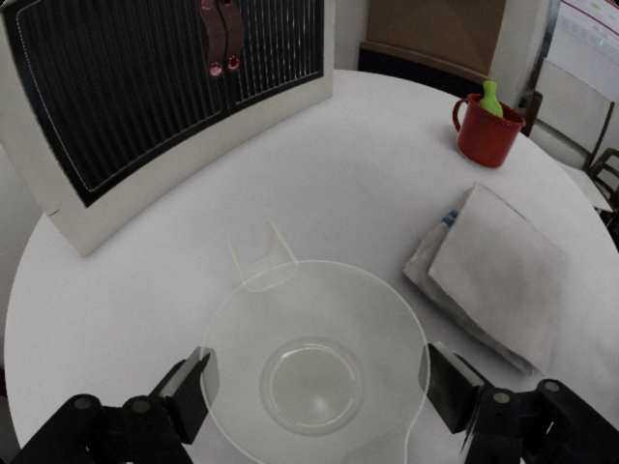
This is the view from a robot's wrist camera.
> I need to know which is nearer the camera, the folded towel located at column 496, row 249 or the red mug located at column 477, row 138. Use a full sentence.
Between the folded towel located at column 496, row 249 and the red mug located at column 477, row 138, the lens is nearest to the folded towel.
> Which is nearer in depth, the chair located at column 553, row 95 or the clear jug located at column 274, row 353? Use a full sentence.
Out of the chair located at column 553, row 95 and the clear jug located at column 274, row 353, closest to the camera is the clear jug.
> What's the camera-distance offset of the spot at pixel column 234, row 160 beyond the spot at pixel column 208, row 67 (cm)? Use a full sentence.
How much farther the spot at pixel column 234, row 160 is than the spot at pixel column 208, row 67 from the camera: 7.9cm.
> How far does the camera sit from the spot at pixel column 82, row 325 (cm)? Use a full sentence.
The z-distance from the camera to the spot at pixel column 82, row 325 is 16.1cm.
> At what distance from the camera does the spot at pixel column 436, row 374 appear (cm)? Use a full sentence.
The range from the camera to the spot at pixel column 436, row 374 is 8.1cm.
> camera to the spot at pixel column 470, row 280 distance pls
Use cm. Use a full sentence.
Seen from the camera, the spot at pixel column 470, row 280 lies at a depth of 17.0cm.
